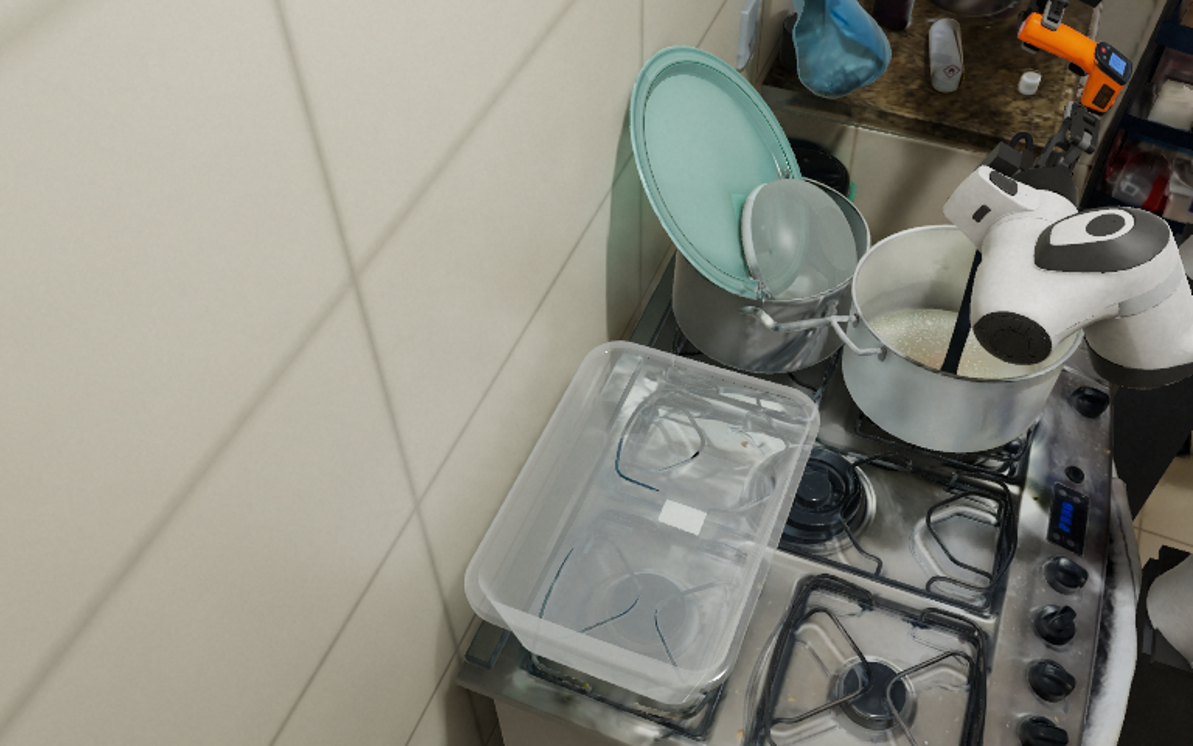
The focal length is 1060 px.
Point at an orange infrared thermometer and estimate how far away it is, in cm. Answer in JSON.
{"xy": [1106, 59], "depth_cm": 129.8}
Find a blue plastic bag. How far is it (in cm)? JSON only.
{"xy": [842, 31], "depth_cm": 164.5}
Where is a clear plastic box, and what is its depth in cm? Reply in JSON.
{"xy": [612, 538], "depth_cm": 128.5}
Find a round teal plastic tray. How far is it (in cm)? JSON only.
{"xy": [690, 132], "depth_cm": 136.3}
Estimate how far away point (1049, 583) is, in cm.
126.6
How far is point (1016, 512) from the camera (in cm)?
133.2
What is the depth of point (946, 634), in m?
1.233
